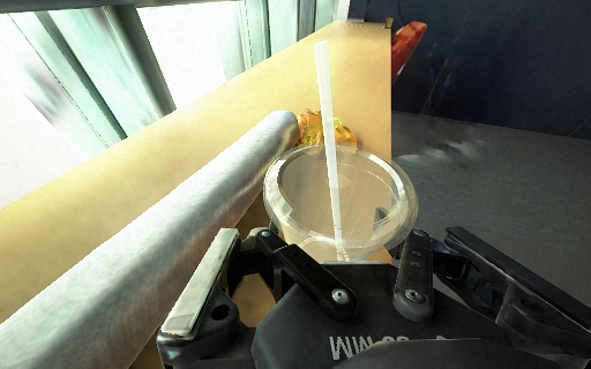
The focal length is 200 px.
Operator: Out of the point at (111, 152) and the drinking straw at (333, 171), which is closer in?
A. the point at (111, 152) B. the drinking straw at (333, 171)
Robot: B
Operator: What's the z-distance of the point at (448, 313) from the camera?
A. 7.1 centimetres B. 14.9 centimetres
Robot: A
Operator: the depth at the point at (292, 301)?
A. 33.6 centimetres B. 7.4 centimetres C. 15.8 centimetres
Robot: B
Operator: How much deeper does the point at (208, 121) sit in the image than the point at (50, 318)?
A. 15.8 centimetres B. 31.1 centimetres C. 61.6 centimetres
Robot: B
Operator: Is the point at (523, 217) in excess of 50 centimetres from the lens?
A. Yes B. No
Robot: A
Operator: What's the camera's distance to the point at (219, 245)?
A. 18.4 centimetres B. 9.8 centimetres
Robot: B
